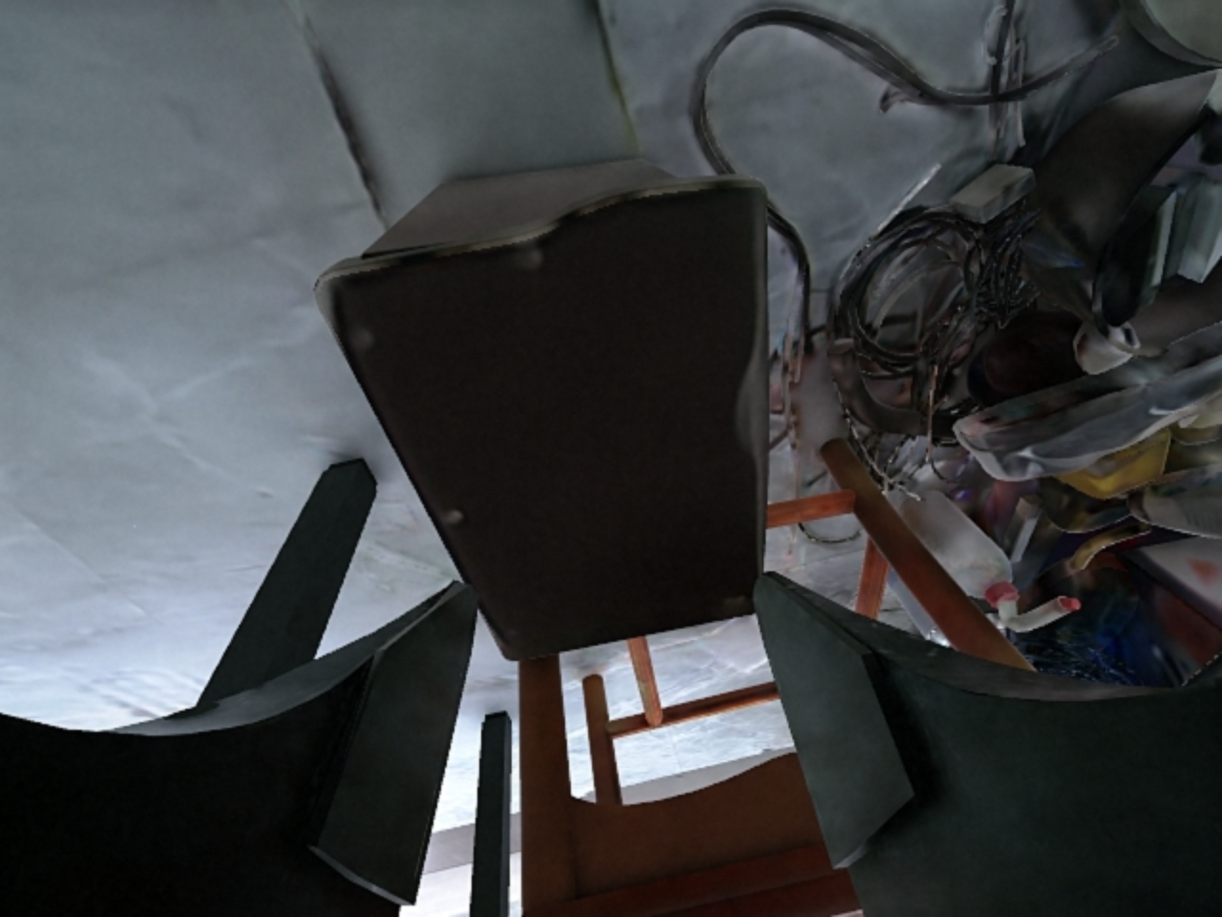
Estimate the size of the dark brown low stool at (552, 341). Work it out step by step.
Actual span ≈ 34.9 cm
Edges: (531, 172), (591, 647)
Span in pixels = √((591 - 531)² + (647 - 172)²) = 479 px
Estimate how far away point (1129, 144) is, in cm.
39.6
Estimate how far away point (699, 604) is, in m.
0.39
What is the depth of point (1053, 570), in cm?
66.8
